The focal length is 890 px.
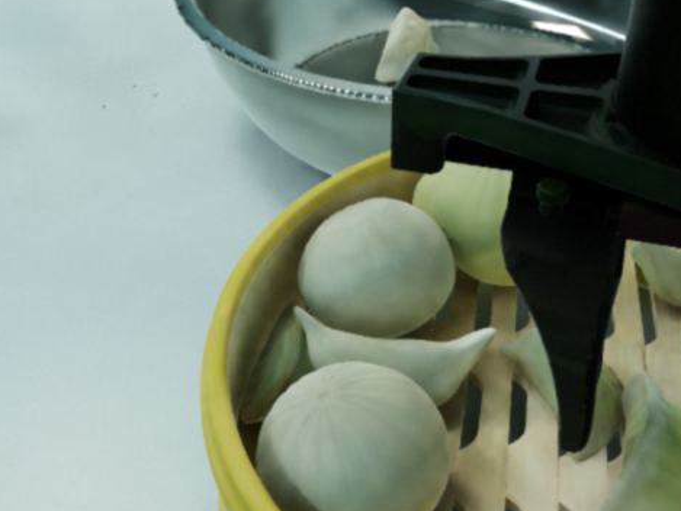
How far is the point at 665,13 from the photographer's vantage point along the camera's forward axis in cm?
14.7

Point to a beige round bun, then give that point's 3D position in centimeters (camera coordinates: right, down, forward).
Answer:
[394,259], at (1.6, 0.1, 26.6)

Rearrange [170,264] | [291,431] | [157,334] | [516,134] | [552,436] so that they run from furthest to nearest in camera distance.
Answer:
[170,264] > [157,334] > [552,436] > [291,431] > [516,134]

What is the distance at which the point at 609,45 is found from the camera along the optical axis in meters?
0.516

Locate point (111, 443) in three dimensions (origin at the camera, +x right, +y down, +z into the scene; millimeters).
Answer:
(-76, 62, 298)

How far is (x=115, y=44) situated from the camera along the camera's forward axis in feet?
1.822

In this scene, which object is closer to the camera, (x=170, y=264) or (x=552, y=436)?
(x=552, y=436)

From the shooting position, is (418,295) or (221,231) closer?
(418,295)

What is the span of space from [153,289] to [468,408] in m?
0.138

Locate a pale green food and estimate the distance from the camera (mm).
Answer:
(677, 442), 223 mm

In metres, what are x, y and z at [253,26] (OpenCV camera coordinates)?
(-0.049, -0.129, 0.505)

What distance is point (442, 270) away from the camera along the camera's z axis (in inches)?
10.85

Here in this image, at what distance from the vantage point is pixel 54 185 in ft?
1.402

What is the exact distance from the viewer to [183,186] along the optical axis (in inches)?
16.63

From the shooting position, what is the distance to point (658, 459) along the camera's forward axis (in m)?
0.220

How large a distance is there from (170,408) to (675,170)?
20.7 cm

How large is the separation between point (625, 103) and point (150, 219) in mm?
274

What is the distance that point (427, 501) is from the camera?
21.8 centimetres

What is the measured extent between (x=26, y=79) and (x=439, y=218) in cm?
32.4
